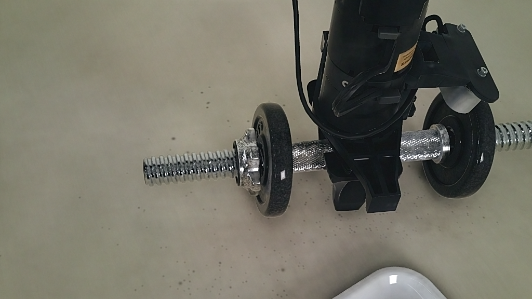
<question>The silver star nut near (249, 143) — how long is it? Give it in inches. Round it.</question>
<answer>approx. 2 inches</answer>
